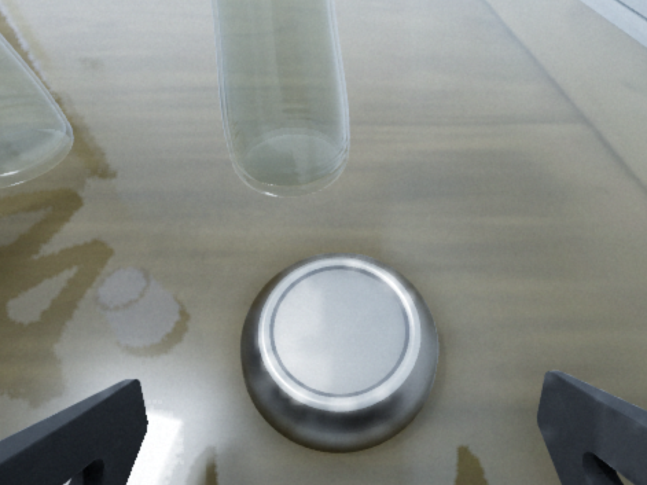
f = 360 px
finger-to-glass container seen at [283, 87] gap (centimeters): 10.0
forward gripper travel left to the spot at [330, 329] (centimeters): 3.1
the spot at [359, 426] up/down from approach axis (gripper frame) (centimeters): down 1.8
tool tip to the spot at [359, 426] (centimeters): 2.0
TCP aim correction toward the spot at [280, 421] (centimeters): left 1.6 and down 1.8
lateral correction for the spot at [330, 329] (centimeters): left 0.3
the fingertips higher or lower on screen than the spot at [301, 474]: higher
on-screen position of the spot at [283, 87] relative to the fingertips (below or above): above
